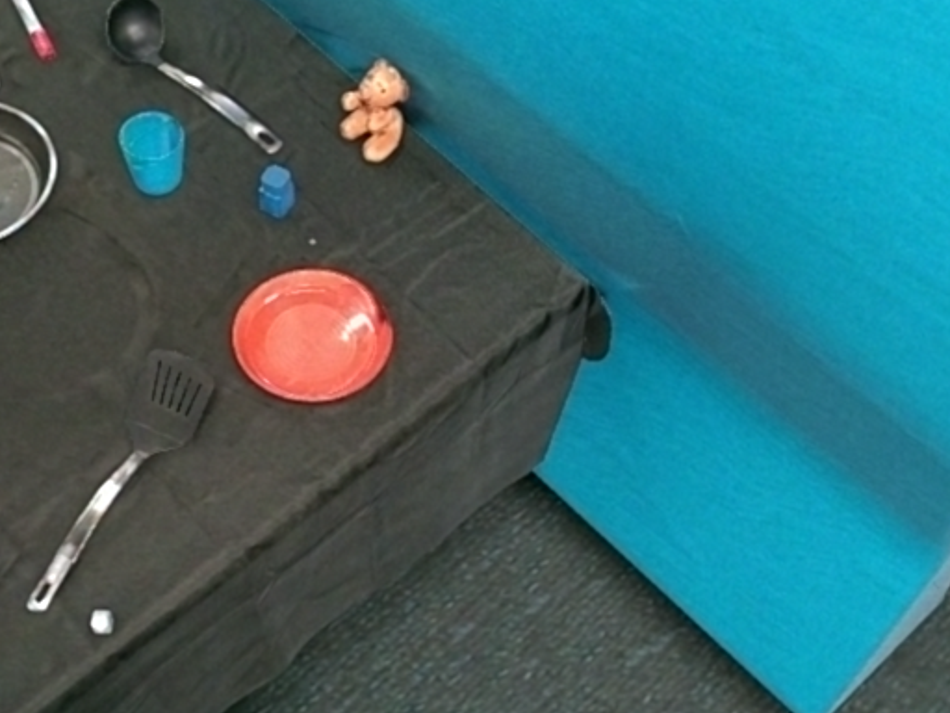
the red plate seen at (292, 318) width (real): 0.2 metres
camera range to the brown teddy bear: 2.0 metres
the spatula seen at (166, 427) to the red plate seen at (292, 318) straight line: 0.2 metres
